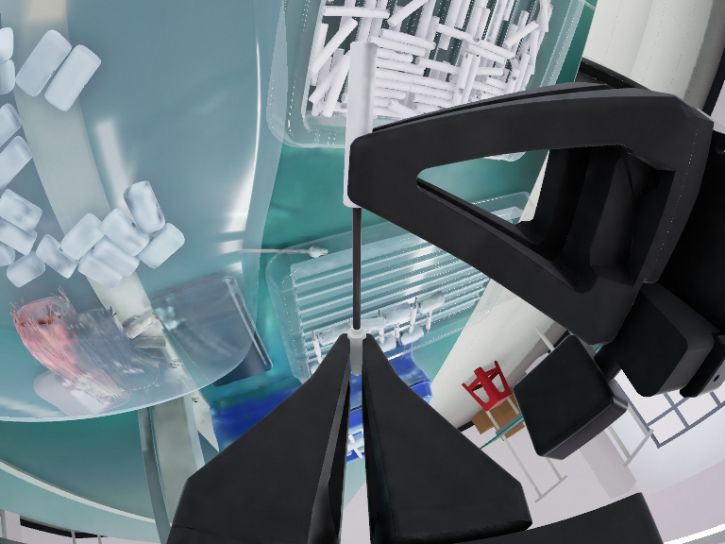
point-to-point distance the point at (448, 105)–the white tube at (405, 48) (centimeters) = 6
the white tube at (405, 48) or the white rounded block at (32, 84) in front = white rounded block
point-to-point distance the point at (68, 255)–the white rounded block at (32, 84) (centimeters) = 12
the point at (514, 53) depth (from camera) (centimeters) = 20
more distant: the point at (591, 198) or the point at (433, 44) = point at (433, 44)
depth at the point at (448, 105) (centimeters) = 21
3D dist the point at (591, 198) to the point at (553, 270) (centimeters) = 2
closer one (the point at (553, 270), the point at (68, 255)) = point at (553, 270)
